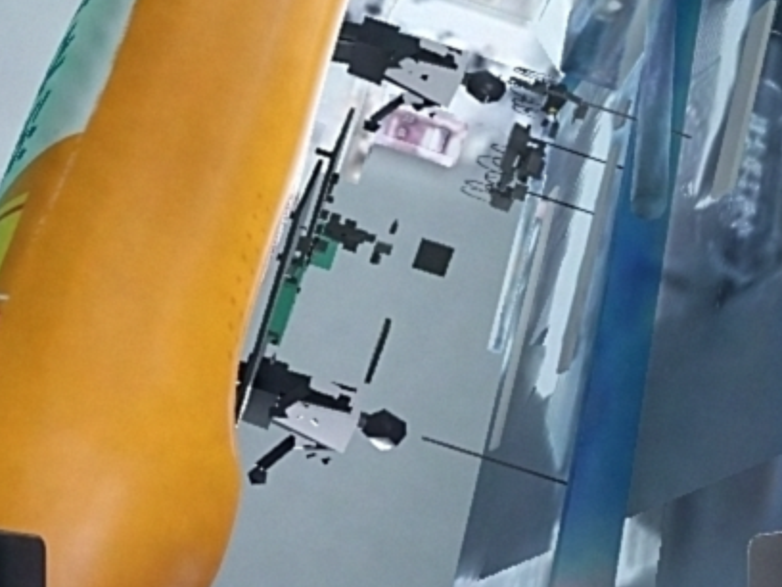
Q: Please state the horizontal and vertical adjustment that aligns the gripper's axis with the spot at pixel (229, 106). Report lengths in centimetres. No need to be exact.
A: 3 centimetres left and 7 centimetres up to line up with the spot at pixel (229, 106).
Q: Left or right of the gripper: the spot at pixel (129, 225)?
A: Left, as far as I can tell.
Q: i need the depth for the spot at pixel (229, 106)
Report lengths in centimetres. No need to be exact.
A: The spot at pixel (229, 106) sits about 22 centimetres away.
